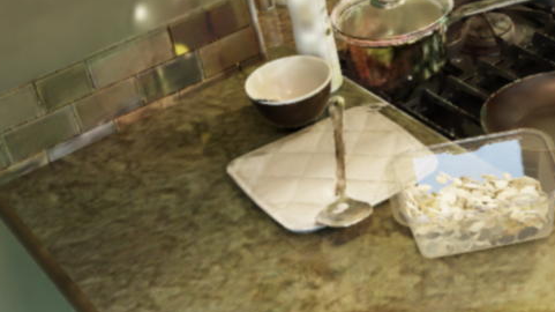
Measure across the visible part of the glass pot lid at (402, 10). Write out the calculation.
Physical size ≈ 19.1 cm
Opposite edges: (331, 10), (451, 10)
Size in pixels = 451 - 331 = 120 px
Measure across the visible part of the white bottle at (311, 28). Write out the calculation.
Physical size ≈ 5.1 cm
Opposite edges: (293, 32), (331, 24)
Size in pixels = sqrt((331 - 293)^2 + (32 - 24)^2) = 39 px
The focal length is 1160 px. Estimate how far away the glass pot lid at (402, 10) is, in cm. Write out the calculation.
Distance = focal length * physical size / size in pixels = 1160 * 19.1 / 120 = 184.6 cm
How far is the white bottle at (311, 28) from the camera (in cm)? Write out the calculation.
Distance = focal length * physical size / size in pixels = 1160 * 5.1 / 39 = 151.7 cm
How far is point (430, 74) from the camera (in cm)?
177.6
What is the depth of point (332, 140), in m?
1.463
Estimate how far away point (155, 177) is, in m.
1.473
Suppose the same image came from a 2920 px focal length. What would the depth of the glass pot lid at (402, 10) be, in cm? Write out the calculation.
Distance = focal length * physical size / size in pixels = 2920 * 19.1 / 120 = 464.8 cm
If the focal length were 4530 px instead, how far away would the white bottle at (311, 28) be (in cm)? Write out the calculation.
Distance = focal length * physical size / size in pixels = 4530 * 5.1 / 39 = 592.4 cm
